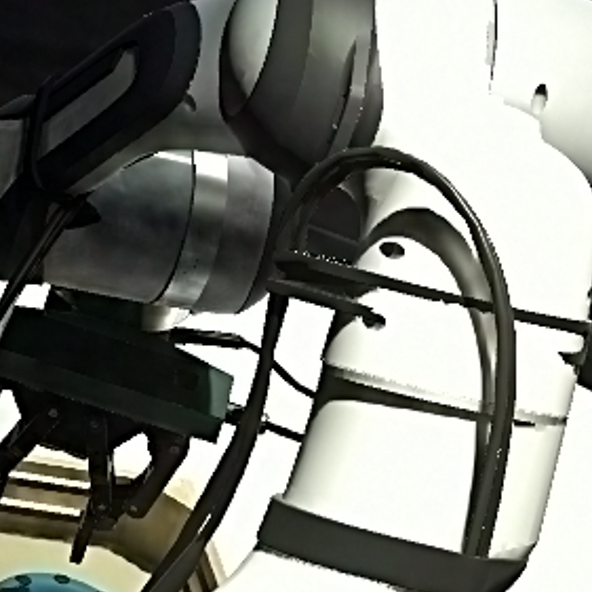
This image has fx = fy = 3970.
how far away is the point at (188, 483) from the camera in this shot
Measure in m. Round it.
about 2.5 m
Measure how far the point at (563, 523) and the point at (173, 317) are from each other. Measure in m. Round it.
about 0.6 m
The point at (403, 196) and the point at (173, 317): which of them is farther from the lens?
the point at (173, 317)
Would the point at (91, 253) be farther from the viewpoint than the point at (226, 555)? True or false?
false
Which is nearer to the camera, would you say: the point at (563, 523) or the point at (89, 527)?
the point at (89, 527)
